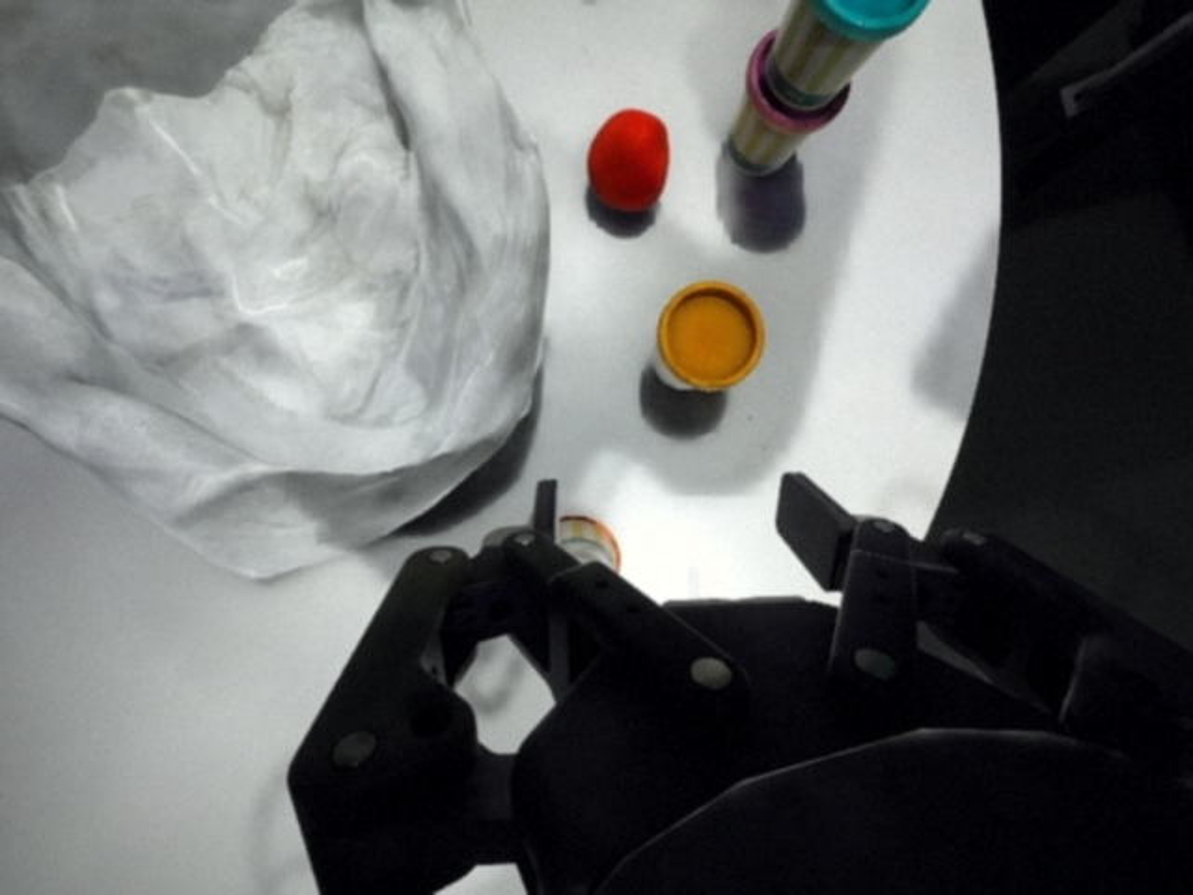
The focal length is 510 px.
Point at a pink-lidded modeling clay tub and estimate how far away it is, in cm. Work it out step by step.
Pixel: (746, 133)
Edges: (732, 122), (786, 158)
Size in the image = sqrt((786 - 732)^2 + (158 - 122)^2) = 65 px
Real size ≈ 3.5 cm
Distance from the camera = focal length * real size / size in the image = 510 * 3.5 / 65 = 27.5 cm
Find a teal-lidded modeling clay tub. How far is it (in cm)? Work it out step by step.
Pixel: (793, 66)
Edges: (773, 41), (849, 78)
Size in the image = sqrt((849 - 773)^2 + (78 - 41)^2) = 85 px
Real size ≈ 3.7 cm
Distance from the camera = focal length * real size / size in the image = 510 * 3.7 / 85 = 22.2 cm
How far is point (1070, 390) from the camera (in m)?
1.085
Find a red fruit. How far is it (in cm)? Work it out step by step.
Pixel: (617, 144)
Edges: (587, 159), (669, 159)
Size in the image = 669 - 587 = 82 px
Real size ≈ 4.2 cm
Distance from the camera = focal length * real size / size in the image = 510 * 4.2 / 82 = 26.1 cm
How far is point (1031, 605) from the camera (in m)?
0.101
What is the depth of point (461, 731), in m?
0.071
